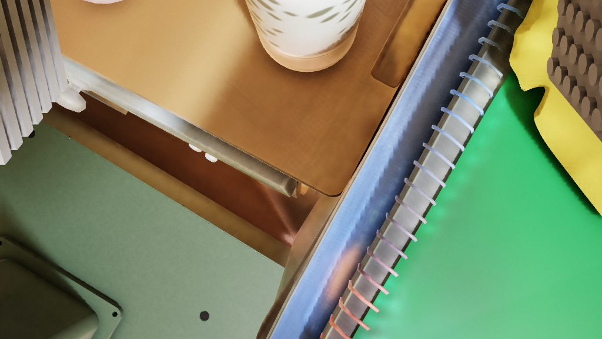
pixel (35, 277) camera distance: 77 centimeters
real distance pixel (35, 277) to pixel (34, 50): 74 centimeters
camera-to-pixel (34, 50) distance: 10 centimeters
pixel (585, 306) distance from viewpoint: 20 centimeters
